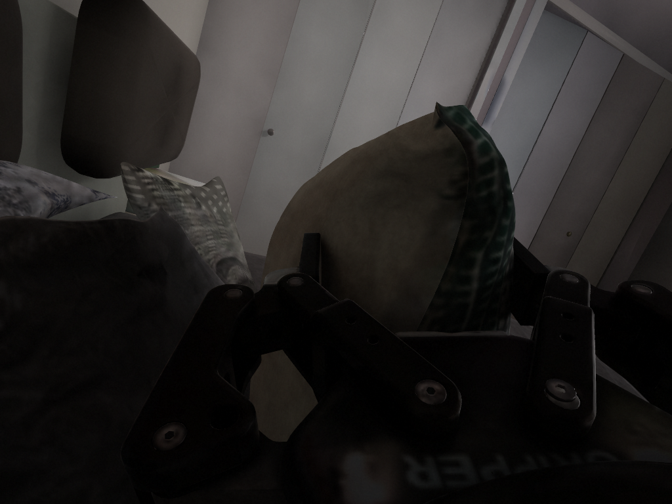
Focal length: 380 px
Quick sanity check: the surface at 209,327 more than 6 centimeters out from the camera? Yes
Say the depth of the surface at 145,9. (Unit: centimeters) Its depth is about 74.2 centimeters.
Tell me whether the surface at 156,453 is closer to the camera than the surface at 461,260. Yes
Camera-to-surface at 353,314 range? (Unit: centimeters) Roughly 9.7 centimeters.
